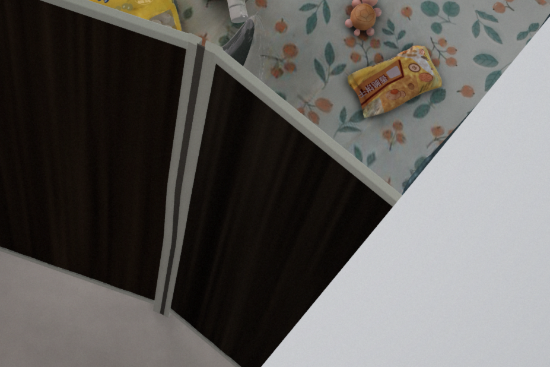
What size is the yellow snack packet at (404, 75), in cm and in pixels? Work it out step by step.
Physical size ~ 15.3 cm
Edge pixels: (358, 97), (433, 63)
Apparent size = sqrt((433 - 358)**2 + (97 - 63)**2) = 82 px
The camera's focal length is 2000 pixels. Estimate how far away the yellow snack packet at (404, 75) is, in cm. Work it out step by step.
Depth = focal length * physical size / apparent size = 2000 * 15.3 / 82 = 373.2 cm
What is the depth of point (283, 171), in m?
2.806
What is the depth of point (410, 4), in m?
3.718
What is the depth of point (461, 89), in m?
3.681
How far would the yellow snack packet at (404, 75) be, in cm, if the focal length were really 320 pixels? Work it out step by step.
Depth = focal length * physical size / apparent size = 320 * 15.3 / 82 = 59.7 cm
